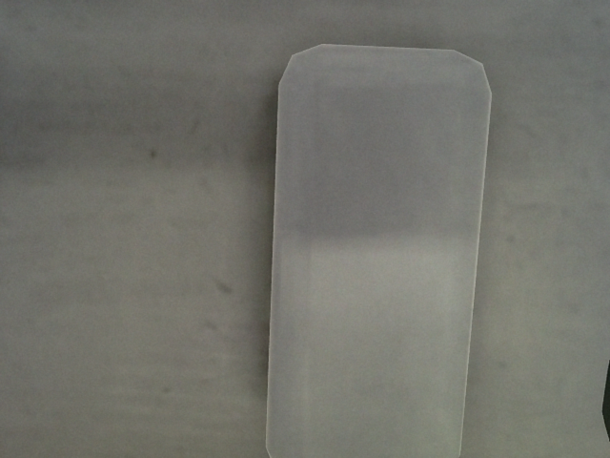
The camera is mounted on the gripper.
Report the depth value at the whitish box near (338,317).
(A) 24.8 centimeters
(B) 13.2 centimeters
B

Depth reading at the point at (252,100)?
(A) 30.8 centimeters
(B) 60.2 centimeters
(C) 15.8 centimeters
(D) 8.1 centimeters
C

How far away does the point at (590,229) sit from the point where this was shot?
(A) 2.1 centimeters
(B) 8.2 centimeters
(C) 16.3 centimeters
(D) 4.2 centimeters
C

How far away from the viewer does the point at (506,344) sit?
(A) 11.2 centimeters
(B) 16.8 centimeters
B

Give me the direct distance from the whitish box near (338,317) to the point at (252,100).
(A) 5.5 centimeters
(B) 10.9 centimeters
A

